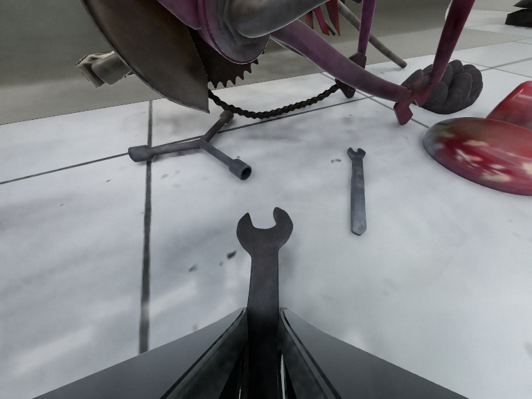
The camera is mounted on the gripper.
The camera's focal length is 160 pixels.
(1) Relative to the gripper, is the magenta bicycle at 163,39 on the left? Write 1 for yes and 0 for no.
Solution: 1
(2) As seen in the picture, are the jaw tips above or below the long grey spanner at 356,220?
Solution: The jaw tips appear below the long grey spanner at 356,220 in the picture.
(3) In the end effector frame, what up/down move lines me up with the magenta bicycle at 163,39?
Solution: Moving 203 mm up aligns it.
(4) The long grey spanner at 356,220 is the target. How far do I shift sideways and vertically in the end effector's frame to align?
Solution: It's 85 mm right and 41 mm up.
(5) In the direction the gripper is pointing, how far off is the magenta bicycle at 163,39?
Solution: Around 55 mm to go.
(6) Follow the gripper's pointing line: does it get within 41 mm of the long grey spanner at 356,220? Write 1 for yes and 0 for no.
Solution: 0
